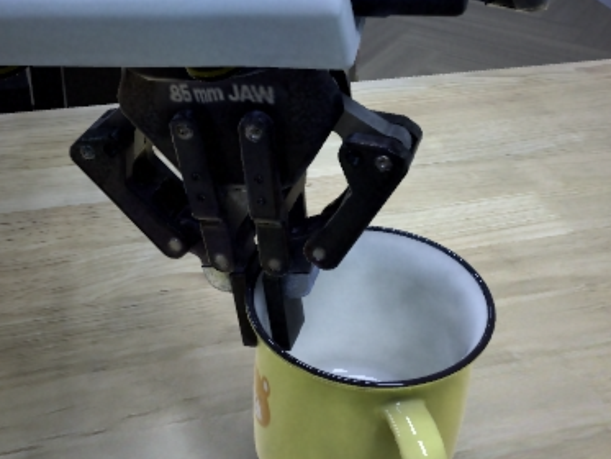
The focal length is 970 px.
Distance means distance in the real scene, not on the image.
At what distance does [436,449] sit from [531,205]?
1.062 feet

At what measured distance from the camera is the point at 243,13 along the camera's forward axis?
213 mm

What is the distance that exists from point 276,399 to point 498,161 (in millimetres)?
356

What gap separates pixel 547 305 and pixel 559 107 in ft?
0.86

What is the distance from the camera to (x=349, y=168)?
0.33 m

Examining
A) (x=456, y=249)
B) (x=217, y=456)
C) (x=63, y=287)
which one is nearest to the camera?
(x=217, y=456)

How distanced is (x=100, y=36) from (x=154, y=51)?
0.043 feet

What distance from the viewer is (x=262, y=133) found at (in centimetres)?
32.8

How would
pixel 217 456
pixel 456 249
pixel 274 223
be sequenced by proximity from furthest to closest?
pixel 456 249
pixel 217 456
pixel 274 223

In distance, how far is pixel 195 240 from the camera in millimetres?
375

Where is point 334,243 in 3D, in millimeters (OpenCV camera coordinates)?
(11, 5, 349)

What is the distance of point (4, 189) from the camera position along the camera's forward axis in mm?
616

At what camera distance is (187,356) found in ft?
1.60

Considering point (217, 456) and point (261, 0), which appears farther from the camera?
point (217, 456)

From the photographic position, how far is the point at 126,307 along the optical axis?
20.48 inches

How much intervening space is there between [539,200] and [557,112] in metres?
0.14

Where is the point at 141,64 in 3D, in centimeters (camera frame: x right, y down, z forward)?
(-3.9, -3.9, 23.4)

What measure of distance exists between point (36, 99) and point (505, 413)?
1.81 meters

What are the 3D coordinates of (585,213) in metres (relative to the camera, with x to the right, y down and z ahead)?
(0.179, -0.010, 0.621)

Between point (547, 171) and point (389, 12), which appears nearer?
point (389, 12)

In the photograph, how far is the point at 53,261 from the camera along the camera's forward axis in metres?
0.55

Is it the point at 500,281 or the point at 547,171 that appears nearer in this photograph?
the point at 500,281

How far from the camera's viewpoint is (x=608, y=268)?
57.0cm
